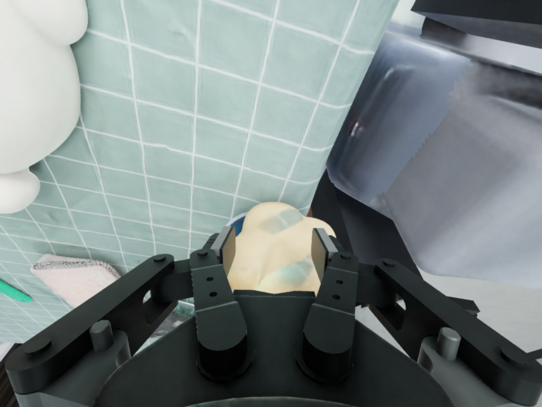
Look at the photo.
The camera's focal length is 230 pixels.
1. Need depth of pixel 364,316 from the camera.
39.0 cm
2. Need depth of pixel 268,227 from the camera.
21.5 cm
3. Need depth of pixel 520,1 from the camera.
23.6 cm
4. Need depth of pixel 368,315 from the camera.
38.8 cm
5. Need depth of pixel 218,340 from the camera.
5.4 cm
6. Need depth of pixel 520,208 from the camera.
22.0 cm
